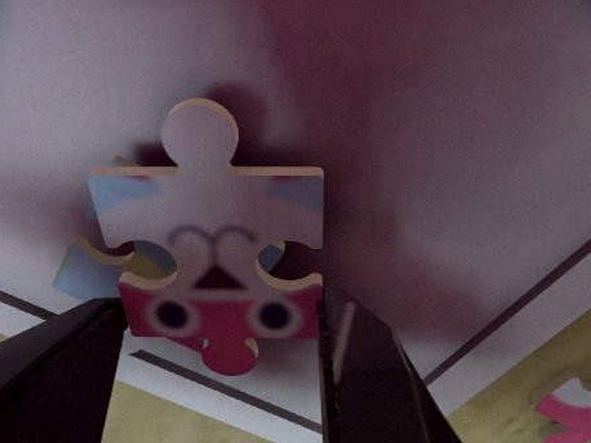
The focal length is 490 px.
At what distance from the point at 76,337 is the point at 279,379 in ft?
0.160

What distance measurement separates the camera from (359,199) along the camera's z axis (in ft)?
0.249

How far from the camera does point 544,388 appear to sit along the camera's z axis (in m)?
0.101

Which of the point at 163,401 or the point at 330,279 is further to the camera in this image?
the point at 163,401

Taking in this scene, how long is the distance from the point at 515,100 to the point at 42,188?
0.236ft

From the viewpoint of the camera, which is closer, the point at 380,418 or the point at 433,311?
the point at 380,418

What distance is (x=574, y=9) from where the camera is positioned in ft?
0.191

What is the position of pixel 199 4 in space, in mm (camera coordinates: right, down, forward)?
(-12, -27, 61)

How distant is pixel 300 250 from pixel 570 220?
0.140 feet

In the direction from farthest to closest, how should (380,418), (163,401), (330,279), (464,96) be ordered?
(163,401) > (330,279) > (464,96) > (380,418)

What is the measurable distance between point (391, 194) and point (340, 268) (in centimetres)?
1.7

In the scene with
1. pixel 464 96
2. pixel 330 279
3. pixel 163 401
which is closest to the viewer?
pixel 464 96

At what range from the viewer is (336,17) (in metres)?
0.061

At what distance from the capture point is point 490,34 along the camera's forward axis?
0.199ft

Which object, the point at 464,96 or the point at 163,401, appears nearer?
the point at 464,96

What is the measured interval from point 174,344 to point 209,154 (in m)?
0.051

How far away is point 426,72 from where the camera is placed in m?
0.064

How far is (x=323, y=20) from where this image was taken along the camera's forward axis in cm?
6.1

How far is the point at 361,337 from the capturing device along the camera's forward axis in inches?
2.22

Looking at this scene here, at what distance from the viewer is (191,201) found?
64 millimetres

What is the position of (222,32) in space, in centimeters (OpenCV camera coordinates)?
(-1.0, -2.5, 6.2)

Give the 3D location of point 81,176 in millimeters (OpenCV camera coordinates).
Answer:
(-33, -7, 77)

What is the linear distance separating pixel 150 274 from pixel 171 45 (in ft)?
0.128
